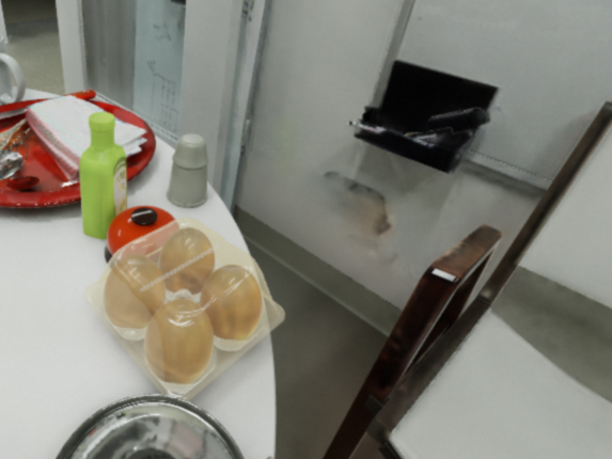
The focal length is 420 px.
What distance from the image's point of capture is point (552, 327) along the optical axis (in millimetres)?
1122

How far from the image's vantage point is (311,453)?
1.05m

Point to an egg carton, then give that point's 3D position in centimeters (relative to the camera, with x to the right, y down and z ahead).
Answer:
(173, 311), at (-8.1, 4.7, 24.2)

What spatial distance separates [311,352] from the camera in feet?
4.09

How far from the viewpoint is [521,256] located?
3.021ft

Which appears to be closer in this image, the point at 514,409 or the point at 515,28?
the point at 514,409

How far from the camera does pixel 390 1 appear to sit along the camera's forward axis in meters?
0.95

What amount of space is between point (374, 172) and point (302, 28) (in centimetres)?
41.6

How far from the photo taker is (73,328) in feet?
0.94

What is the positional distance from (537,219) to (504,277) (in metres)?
0.12

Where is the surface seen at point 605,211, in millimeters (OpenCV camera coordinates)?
(449, -45, 867)

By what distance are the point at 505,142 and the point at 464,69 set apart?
0.543 ft

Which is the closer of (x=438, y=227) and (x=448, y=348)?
(x=448, y=348)

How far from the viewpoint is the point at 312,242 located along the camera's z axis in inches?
54.55

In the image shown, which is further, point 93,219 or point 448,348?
point 448,348

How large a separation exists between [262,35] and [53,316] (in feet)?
3.37

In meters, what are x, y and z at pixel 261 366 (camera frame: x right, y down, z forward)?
(-0.039, 0.094, 0.314)

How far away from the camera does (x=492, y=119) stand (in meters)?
0.96
